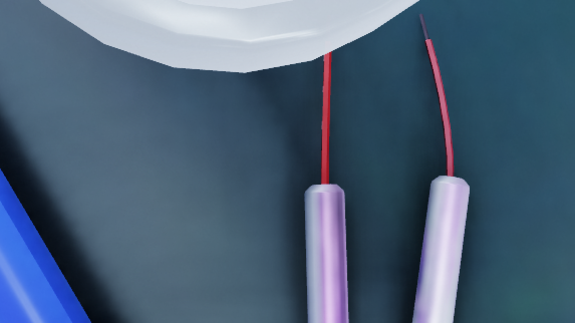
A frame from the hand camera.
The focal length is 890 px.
The spot at pixel 35,106 lies at roughly 13.1 cm from the camera.
The estimated depth of the spot at pixel 31,131 from the camera is 13.1 cm.
From the viewpoint of this photo, the spot at pixel 487,270 is 13.7 cm away.
Seen from the camera, the spot at pixel 325,216 lies at a depth of 12.8 cm.
The distance from the camera to the spot at pixel 95,56 is 13.3 cm.
Along the camera's viewing axis, the spot at pixel 73,94 is 13.2 cm out.
The spot at pixel 568,168 sits 14.0 cm from the camera.
The direct distance between the spot at pixel 95,56 and the spot at pixel 487,270 works out to 6.8 cm.
